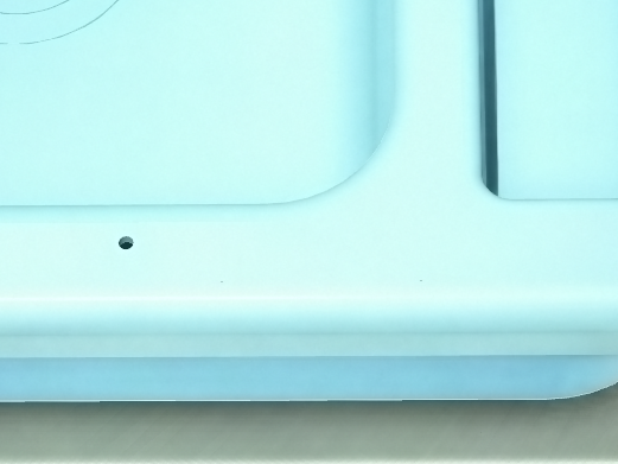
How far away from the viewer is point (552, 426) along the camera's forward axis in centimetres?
80.3

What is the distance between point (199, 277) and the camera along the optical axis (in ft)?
2.334

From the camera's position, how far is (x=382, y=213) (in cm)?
71.7

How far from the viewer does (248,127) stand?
0.796 metres

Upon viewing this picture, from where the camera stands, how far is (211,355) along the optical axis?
72.1 centimetres

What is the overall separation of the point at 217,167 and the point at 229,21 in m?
0.037

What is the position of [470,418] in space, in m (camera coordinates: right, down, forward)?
(0.035, 0.041, 0.804)

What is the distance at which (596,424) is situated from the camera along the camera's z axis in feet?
2.633

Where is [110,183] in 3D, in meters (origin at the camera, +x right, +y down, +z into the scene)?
(-0.042, -0.010, 0.790)

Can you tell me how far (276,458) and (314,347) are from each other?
0.088 m

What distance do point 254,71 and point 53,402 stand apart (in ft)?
0.278

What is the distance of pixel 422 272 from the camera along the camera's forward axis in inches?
27.98

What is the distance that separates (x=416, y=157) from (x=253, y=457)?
0.105 metres

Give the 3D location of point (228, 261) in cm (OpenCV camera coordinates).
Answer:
(-1.6, 0.6, 71.3)

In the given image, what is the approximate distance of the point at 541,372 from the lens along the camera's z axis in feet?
2.562

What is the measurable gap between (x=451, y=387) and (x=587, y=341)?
0.265 ft

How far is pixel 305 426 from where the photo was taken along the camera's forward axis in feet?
2.638
